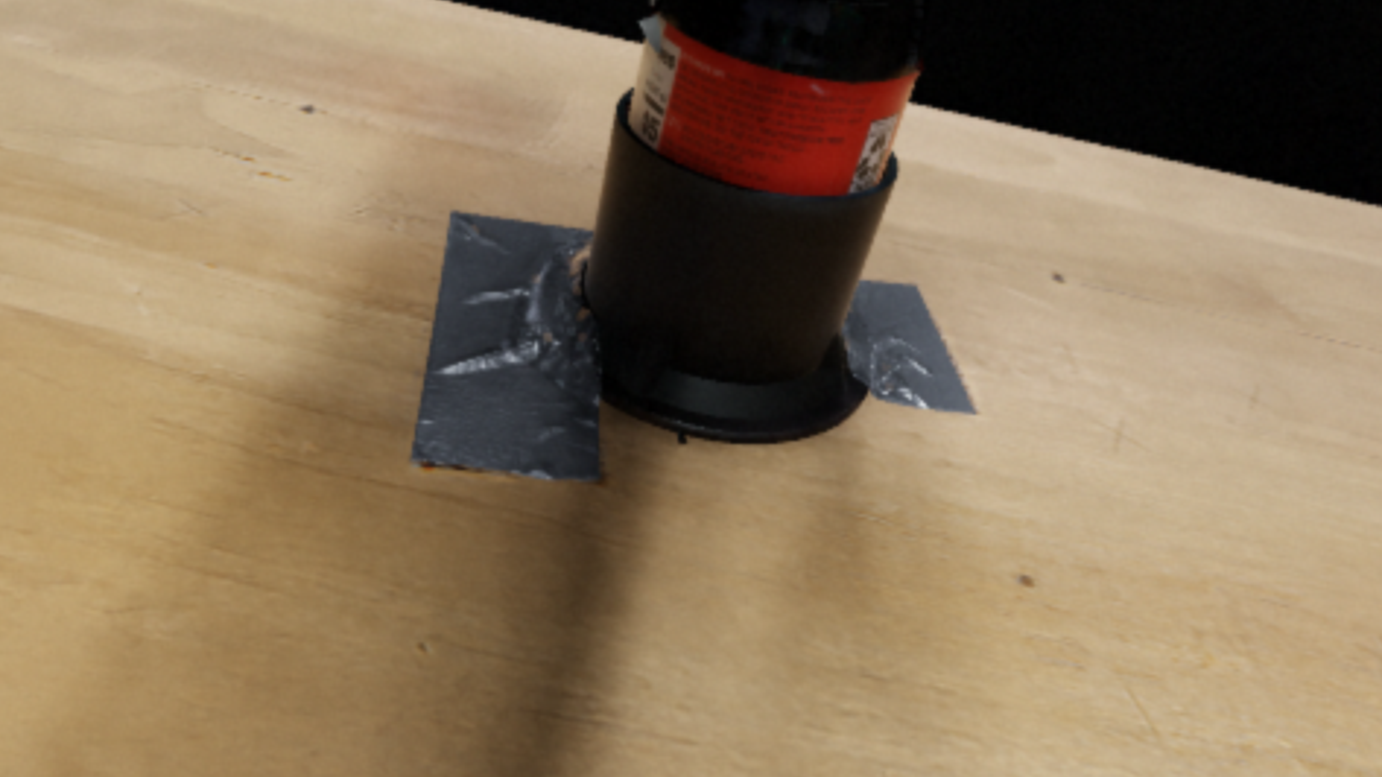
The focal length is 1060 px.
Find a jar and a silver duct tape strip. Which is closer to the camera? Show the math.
Jar: pixel (761, 42), depth ≈ 24.6 cm
Silver duct tape strip: pixel (498, 395), depth ≈ 28.8 cm
Compare the depths: 24.6 < 28.8
Closer to the camera: jar
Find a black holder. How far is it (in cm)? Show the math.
Pixel: (708, 258)
Opposite edges: (590, 252), (850, 306)
Span in pixels = √((850 - 590)² + (306 - 252)²) = 266 px
Real span ≈ 7.4 cm
Distance from the camera = focal length · real span / span in pixels = 1060 · 7.4 / 266 = 29.5 cm
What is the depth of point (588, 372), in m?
0.30
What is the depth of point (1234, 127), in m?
0.75
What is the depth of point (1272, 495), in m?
0.31
